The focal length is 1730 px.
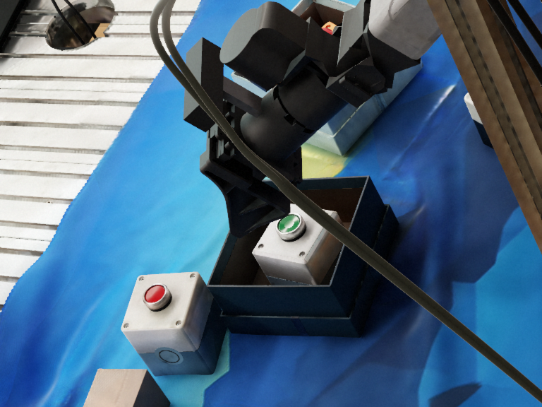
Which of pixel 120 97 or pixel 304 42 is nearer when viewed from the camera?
pixel 304 42

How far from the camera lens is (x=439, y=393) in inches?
64.79

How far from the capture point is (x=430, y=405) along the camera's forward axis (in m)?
1.637

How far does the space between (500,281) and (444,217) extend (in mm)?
112

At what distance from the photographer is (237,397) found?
5.753 feet

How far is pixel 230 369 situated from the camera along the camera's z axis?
70.19 inches

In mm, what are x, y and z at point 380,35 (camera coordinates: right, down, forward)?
(94, -143, 1472)

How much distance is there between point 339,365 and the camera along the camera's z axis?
1.729 m

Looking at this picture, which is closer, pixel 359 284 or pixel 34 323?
pixel 359 284

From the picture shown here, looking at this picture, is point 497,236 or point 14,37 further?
point 14,37

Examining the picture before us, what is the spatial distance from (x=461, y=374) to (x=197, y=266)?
36.9cm

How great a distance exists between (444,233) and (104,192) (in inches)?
18.10

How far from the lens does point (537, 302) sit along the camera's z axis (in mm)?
1685

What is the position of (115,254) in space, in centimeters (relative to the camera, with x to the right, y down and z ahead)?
(-17.7, 5.7, 196.5)

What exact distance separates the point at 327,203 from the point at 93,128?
1.444 feet

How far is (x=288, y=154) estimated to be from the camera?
160.4 centimetres

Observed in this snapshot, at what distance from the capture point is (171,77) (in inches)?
84.45
